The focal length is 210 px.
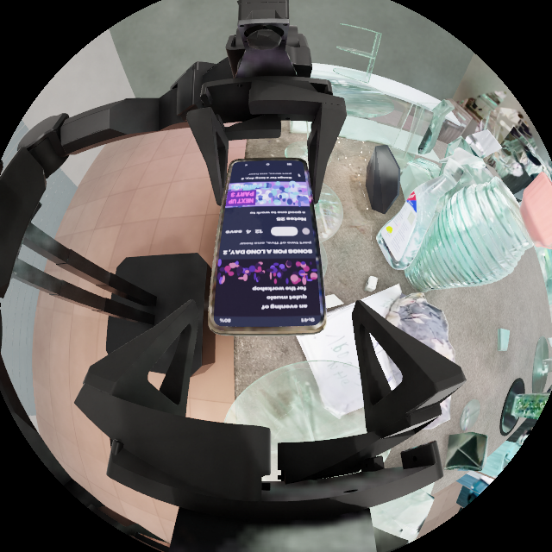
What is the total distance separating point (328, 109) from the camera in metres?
0.109

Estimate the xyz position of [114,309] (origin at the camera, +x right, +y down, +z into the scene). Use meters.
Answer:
(-0.590, 0.121, 0.584)

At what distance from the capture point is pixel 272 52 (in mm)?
75

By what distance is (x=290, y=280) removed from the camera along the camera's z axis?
12.8 centimetres

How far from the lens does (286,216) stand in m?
0.146

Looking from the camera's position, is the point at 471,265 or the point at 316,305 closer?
the point at 316,305

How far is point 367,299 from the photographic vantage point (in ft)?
1.090

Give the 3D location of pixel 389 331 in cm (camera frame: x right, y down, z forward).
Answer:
(5.1, 2.5, 8.1)

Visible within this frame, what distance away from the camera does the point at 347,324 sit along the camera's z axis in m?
0.319

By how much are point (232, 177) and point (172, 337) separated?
137 mm

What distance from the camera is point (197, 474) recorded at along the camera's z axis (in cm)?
3.1

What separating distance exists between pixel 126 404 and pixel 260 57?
0.191 meters

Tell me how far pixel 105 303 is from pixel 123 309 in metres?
0.107

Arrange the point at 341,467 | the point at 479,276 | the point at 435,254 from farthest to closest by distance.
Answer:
1. the point at 435,254
2. the point at 479,276
3. the point at 341,467

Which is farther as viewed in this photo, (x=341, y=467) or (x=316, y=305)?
(x=316, y=305)

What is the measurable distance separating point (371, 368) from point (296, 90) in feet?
0.629

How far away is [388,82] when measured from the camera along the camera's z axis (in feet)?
1.293
